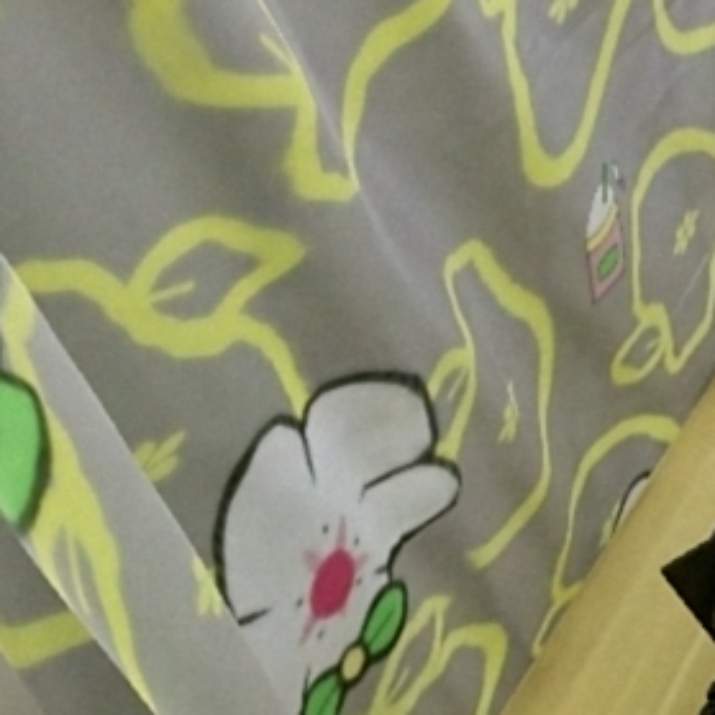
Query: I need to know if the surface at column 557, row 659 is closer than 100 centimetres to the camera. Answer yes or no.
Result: yes
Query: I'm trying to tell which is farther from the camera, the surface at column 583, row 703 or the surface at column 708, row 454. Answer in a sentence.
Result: The surface at column 708, row 454 sits farther back.
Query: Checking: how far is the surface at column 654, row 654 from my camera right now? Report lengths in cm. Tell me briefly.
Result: Close to 81.5 centimetres.
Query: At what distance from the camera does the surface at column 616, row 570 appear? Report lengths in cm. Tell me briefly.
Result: Close to 87.3 centimetres.
